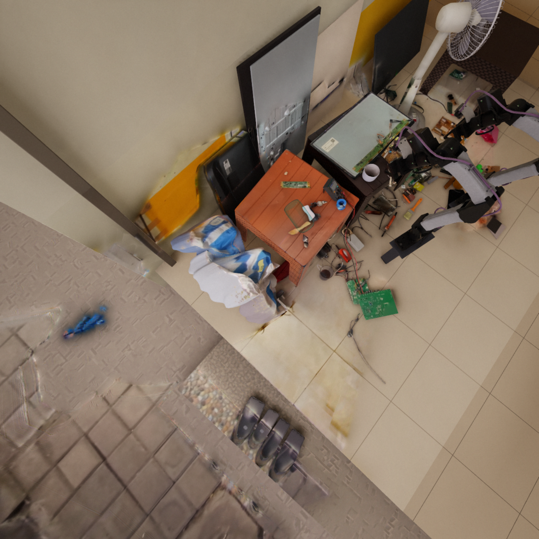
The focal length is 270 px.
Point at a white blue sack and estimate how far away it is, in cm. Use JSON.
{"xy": [244, 273], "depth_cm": 136.9}
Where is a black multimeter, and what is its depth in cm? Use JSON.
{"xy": [332, 187], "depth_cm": 133.5}
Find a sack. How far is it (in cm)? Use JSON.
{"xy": [203, 238], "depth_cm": 137.4}
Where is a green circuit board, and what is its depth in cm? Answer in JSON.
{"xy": [379, 308], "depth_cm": 158.9}
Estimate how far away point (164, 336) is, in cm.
185.6
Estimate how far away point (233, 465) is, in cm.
167.5
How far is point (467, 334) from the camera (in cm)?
160.4
